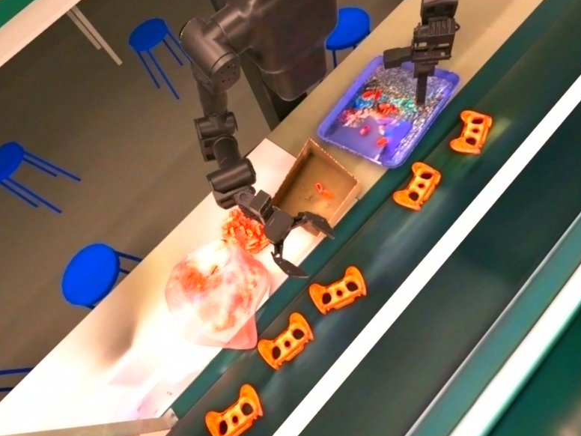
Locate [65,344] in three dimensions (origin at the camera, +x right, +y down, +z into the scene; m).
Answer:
(-0.738, 0.414, 1.078)

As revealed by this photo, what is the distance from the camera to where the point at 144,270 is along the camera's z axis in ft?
3.685

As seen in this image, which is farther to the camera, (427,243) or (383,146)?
(383,146)

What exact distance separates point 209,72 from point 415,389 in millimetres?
864

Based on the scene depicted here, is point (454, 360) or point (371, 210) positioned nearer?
point (454, 360)

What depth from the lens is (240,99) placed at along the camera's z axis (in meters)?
2.442

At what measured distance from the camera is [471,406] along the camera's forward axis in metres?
0.757

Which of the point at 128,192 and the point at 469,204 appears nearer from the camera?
the point at 469,204

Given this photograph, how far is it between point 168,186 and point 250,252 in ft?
4.736

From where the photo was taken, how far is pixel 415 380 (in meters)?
0.803

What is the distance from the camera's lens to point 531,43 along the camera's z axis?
1.123 metres

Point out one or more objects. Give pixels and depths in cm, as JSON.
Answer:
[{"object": "orange controller shell", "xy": [466, 117], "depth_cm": 103.9}]

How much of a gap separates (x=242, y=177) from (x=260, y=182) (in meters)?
0.283

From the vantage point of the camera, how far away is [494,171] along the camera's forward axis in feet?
3.174

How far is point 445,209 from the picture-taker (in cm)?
95.7

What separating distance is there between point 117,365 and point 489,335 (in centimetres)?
101.1

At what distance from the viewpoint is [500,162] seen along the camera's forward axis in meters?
0.974

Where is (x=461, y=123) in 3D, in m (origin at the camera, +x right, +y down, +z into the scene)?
(0.520, -0.289, 1.057)
